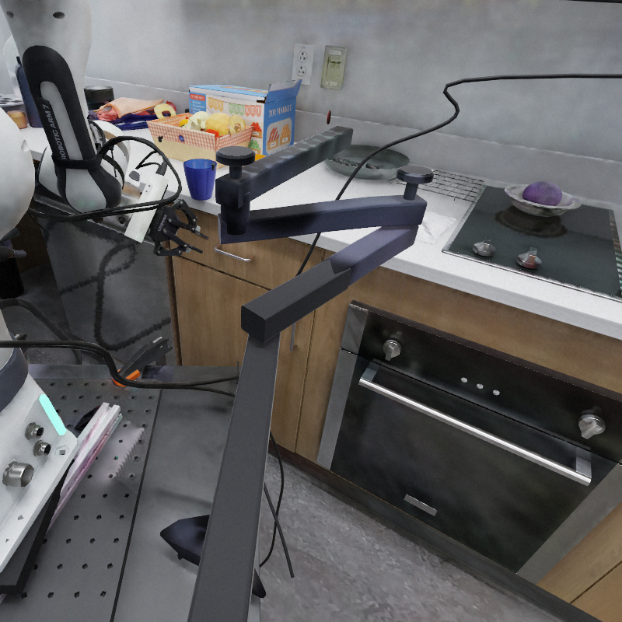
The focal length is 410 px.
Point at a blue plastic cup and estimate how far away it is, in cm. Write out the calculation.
Pixel: (202, 190)
Edge pixels: (200, 158), (200, 200)
Size in the image = 200 − 158 = 42 px
True size ≈ 10.3 cm
Depth = focal length × true size / size in the image = 410 × 10.3 / 42 = 100.5 cm
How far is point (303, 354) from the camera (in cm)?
108.1
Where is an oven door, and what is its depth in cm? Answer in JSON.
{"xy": [471, 447], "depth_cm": 90.5}
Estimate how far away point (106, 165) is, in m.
0.675
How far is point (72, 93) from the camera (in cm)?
56.3
